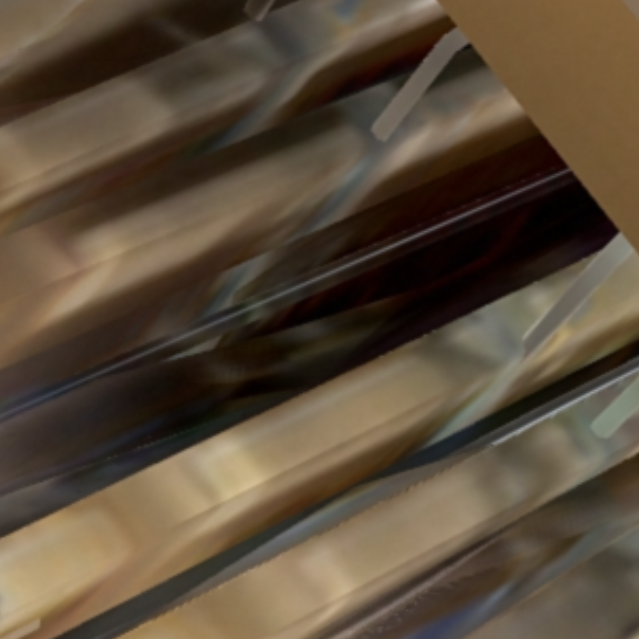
Find the depth of the hanger located at (297, 589). Use a full sentence. Answer: From where the picture was taken, the hanger located at (297, 589) is about 623 mm away.
Are the camera and point (64, 81) more than 500 mm apart? True or false? Answer: True.
What is the depth value of point (202, 176)? Tell me briefly. Answer: The distance from the camera to point (202, 176) is 662 mm.
I'm trying to figure out how much farther back point (288, 9) is than point (172, 612). Any idea? Use a full sentence. Answer: The distance from the camera to point (288, 9) minus the distance to point (172, 612) comes out to 96 mm.
